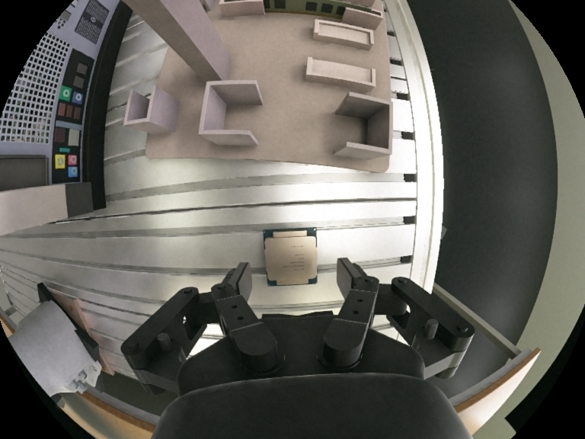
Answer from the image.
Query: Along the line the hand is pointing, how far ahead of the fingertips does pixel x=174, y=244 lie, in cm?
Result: About 3.1 centimeters
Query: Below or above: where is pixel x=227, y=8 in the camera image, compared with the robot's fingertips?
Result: Above
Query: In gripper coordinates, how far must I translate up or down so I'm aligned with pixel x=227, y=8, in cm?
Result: Up by 23.7 centimeters
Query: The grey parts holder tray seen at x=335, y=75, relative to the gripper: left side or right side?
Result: Right
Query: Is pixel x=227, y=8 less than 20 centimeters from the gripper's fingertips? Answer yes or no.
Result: No
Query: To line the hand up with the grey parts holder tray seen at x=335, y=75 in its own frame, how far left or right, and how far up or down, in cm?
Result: Right by 3.4 centimeters, then up by 15.5 centimeters
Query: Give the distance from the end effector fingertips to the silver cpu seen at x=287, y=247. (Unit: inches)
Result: About 1.1 inches
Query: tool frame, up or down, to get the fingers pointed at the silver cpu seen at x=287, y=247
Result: Up
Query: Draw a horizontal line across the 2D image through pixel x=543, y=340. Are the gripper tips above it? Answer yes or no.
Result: Yes
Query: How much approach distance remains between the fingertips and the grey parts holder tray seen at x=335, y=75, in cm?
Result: About 1.5 centimeters
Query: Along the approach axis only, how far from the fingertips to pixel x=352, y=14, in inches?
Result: About 0.4 inches
